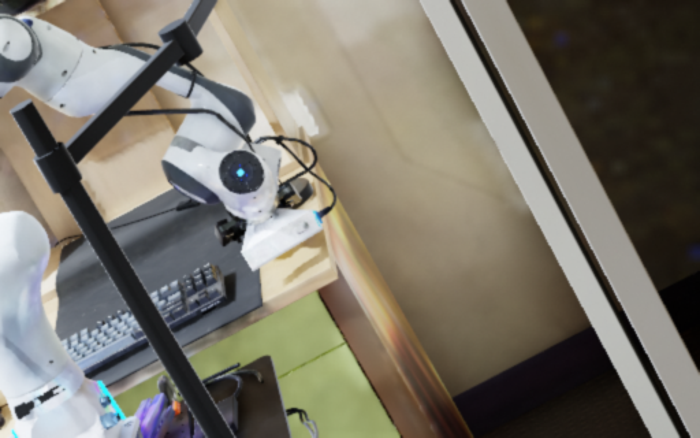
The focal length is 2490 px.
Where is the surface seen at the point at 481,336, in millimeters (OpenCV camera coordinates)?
(262, 232, 4943)

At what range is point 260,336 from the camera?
13.647ft

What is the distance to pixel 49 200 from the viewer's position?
4735mm

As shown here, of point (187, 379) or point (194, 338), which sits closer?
point (187, 379)

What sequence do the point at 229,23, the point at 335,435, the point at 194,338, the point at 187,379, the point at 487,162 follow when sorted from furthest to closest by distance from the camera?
the point at 487,162, the point at 229,23, the point at 335,435, the point at 194,338, the point at 187,379

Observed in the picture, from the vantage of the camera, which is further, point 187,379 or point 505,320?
point 505,320

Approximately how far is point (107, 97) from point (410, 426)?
0.834 m

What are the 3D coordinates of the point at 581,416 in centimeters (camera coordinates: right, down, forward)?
(45.3, 38.6, 485.6)

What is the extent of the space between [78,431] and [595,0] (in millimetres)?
1603

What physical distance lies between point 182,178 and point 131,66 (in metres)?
0.193

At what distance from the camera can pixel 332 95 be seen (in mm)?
4765

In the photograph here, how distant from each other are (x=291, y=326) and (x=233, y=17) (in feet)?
2.412

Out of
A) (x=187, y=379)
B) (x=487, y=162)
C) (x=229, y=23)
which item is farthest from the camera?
(x=487, y=162)

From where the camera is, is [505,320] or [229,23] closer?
[229,23]

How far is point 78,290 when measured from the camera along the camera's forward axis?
14.748 feet

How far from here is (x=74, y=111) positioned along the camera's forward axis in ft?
12.461

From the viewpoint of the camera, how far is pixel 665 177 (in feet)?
15.943

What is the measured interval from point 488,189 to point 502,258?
145 mm

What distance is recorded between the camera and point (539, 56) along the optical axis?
4.766 m

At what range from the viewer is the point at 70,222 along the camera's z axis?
4.751 m

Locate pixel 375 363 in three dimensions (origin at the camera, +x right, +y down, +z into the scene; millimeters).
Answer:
(43, 243, 4185)

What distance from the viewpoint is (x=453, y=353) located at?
495.1 centimetres

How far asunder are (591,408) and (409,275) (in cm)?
44.1
